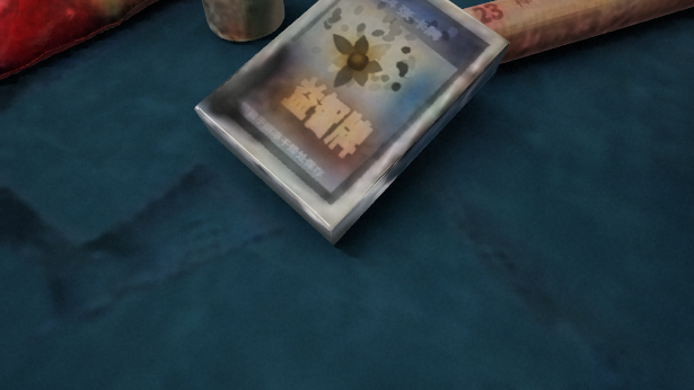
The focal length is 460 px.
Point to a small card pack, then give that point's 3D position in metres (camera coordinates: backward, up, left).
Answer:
[332, 82], at (-0.150, 0.037, 0.005)

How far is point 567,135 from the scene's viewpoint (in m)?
0.18

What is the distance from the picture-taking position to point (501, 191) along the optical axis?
16.5cm

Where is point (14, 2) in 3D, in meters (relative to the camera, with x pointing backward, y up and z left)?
(-0.204, 0.086, 0.149)

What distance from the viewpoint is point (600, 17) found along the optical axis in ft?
0.66

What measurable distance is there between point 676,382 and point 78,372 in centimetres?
16.3

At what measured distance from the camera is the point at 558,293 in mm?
140

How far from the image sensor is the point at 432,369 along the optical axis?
126 mm

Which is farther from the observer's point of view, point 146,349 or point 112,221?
point 112,221

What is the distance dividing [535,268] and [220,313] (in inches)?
3.88

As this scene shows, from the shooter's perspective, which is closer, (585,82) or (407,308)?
(407,308)

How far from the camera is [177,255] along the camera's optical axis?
151 mm

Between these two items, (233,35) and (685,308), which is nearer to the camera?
(685,308)

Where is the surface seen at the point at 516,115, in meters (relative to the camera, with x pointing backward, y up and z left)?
(-0.189, 0.033, -0.070)

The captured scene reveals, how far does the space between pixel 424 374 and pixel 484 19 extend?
140 millimetres

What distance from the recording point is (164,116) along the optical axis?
19.3cm

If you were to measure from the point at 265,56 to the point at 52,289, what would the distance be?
0.330 feet

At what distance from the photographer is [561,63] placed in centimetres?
21.0
